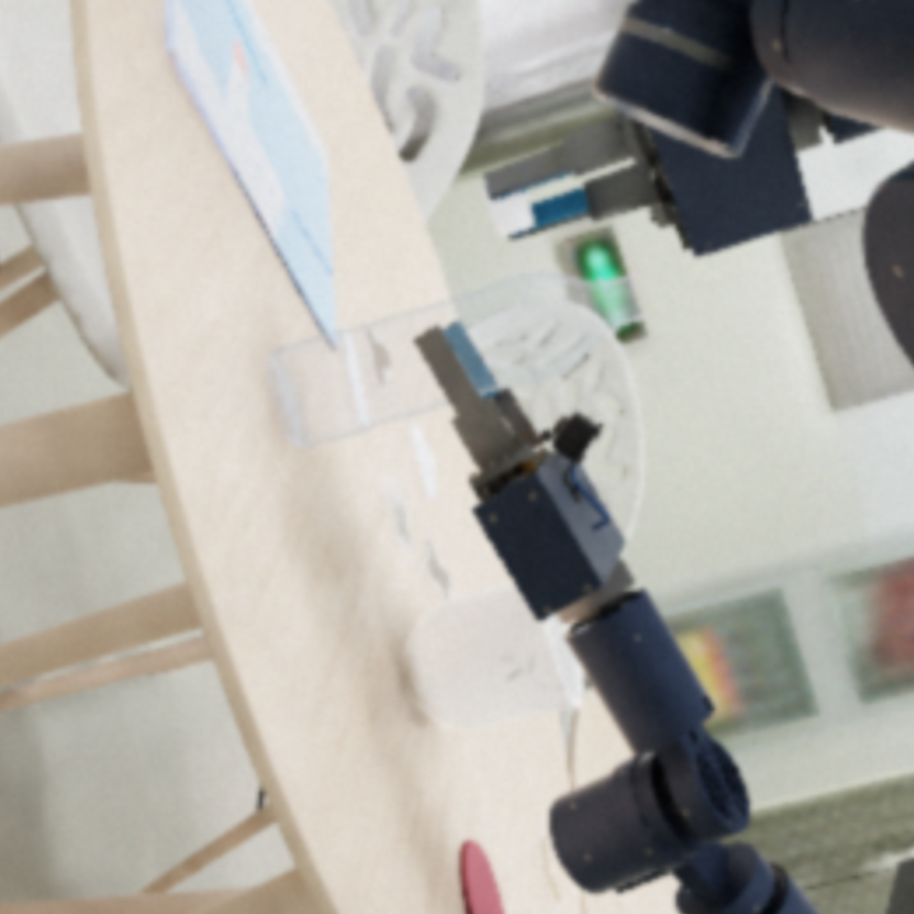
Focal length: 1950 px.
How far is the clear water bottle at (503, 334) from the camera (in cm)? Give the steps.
Real span ≈ 21.8 cm
Endpoints: (273, 400), (637, 297)
Span in pixels = √((637 − 273)² + (400 − 297)²) = 378 px
Depth = focal length × real span / span in pixels = 1950 × 21.8 / 378 = 112.5 cm
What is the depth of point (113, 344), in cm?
190.6
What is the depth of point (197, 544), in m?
0.945
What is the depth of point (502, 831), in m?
1.439
